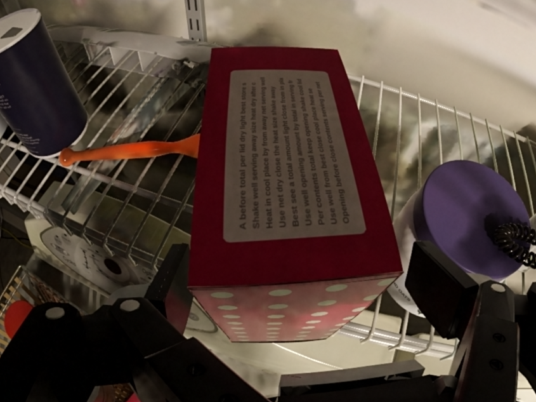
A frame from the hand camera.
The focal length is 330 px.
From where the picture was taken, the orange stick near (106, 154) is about 297mm away.
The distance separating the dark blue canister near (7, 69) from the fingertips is 265mm.
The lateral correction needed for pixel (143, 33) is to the left.
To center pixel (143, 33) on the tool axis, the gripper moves 166mm left and 155mm up.
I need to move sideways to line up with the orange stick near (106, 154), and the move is 157mm left.
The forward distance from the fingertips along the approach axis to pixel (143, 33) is 330mm.
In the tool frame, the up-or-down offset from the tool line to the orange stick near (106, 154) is 12mm up.
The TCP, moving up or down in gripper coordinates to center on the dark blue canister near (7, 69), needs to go 98mm up.
